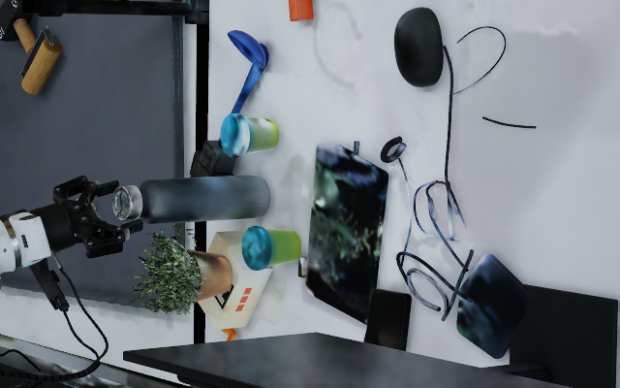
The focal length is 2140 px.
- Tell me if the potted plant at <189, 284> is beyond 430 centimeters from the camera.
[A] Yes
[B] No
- [B]
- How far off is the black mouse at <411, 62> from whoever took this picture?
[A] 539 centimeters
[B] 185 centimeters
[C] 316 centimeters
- [C]
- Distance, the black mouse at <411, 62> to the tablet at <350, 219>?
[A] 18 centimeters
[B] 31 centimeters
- [B]
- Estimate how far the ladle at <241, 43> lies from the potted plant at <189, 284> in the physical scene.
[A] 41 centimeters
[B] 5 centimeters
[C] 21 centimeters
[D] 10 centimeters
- [A]
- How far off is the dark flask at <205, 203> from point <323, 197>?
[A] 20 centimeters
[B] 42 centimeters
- [A]
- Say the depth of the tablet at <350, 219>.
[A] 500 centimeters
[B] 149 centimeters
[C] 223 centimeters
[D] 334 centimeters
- [D]
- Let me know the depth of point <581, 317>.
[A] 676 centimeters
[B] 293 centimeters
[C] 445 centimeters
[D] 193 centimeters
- [B]
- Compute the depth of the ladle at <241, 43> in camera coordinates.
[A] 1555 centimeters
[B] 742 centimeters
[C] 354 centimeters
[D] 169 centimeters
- [C]
